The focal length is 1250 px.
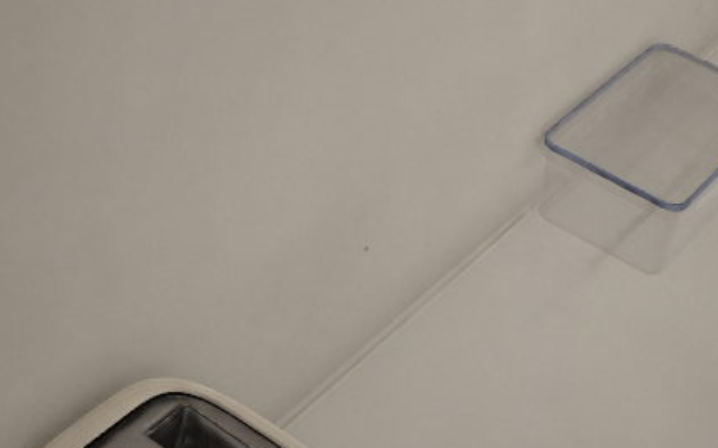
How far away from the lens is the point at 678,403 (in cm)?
85.5

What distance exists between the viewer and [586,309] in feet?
3.017

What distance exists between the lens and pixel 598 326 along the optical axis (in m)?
0.907

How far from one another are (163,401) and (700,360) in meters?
0.432

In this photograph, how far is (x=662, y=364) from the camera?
882mm

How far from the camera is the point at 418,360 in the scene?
0.871m

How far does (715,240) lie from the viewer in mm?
989

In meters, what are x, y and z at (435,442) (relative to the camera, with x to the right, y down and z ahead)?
(0.050, 0.142, 0.817)

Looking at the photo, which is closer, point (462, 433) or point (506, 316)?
point (462, 433)

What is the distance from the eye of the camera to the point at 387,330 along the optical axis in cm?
88.8

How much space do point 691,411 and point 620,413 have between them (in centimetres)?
5.1

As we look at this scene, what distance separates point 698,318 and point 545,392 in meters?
0.147

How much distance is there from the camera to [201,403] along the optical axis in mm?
621

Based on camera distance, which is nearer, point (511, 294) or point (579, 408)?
point (579, 408)

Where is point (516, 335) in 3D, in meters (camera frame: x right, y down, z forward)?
(0.113, 0.080, 0.895)

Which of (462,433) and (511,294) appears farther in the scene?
(511,294)

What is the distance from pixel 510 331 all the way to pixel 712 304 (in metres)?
0.162
